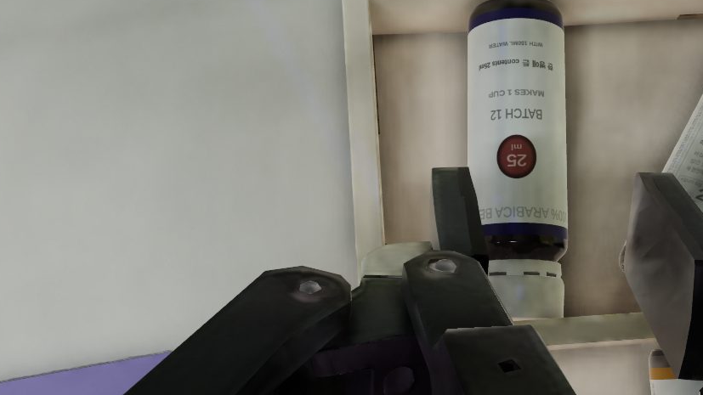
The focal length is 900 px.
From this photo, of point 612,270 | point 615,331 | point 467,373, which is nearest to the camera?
point 467,373

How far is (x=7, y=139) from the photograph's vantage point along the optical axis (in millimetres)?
240

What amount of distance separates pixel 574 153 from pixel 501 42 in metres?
0.039

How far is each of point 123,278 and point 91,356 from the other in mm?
21

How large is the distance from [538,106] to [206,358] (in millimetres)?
128

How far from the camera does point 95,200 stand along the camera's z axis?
0.236m

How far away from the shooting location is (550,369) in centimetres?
9.5

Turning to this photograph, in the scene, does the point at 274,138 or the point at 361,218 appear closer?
the point at 361,218

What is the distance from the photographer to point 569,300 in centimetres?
22.6

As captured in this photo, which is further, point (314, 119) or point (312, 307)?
point (314, 119)

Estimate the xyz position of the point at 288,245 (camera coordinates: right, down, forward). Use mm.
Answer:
(-16, 12, 233)

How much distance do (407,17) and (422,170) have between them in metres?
0.039

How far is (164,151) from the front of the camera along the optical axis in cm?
23.8

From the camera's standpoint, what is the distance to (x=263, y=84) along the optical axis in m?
0.241

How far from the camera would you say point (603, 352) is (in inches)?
8.79

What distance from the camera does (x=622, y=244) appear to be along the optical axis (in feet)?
0.749

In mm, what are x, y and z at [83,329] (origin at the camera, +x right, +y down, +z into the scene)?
(-67, 33, 230)
